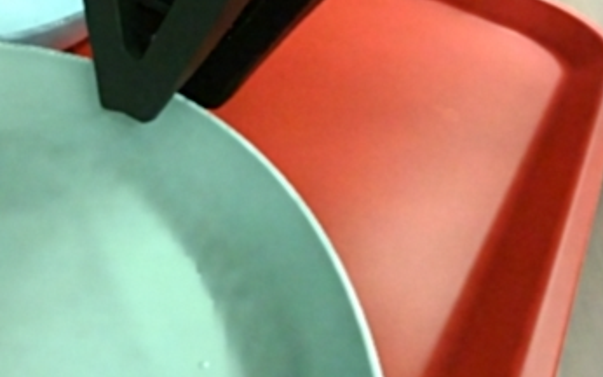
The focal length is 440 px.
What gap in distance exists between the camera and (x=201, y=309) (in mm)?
99

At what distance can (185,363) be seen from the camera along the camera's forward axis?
0.295ft

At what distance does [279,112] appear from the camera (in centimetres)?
16.5

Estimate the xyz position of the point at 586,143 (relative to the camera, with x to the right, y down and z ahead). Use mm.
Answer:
(92, -14, 167)

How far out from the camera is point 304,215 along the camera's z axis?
9.7cm

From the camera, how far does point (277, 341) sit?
0.095 metres

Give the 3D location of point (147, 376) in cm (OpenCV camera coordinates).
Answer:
(-3.3, 3.9, 8.6)

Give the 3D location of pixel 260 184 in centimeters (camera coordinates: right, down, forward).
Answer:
(-1.1, -0.1, 10.6)

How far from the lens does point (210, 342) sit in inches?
3.72

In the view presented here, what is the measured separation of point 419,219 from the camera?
14.3cm

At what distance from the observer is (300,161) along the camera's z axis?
14.9cm

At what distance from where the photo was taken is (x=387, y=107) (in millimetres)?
183
